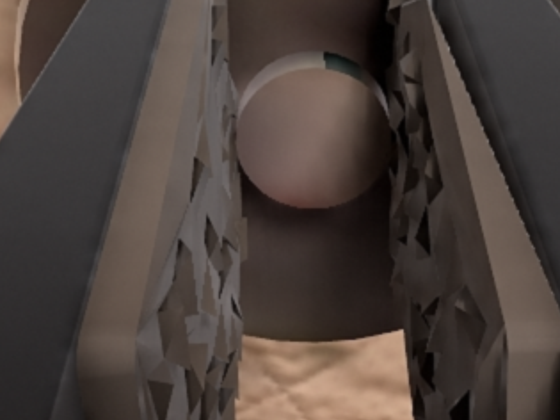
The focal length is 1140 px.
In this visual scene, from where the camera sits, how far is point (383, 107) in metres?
0.079

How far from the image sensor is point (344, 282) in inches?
3.63

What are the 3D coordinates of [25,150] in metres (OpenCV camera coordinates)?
(-0.011, -0.003, 0.049)

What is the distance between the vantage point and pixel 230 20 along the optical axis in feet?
0.264

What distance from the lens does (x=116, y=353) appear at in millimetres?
38

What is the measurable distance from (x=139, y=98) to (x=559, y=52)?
0.80 inches

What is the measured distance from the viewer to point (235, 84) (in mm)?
82

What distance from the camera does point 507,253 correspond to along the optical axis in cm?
4.1

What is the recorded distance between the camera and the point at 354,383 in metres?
0.246

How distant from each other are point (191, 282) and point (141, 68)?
0.047 feet

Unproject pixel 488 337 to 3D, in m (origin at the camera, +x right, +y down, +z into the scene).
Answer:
(0.007, 0.004, 0.040)

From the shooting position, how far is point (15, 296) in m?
0.039

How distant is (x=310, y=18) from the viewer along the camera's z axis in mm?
80

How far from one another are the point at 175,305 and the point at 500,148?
0.016 meters

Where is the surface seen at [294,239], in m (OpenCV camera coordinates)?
(0.001, 0.002, 0.089)
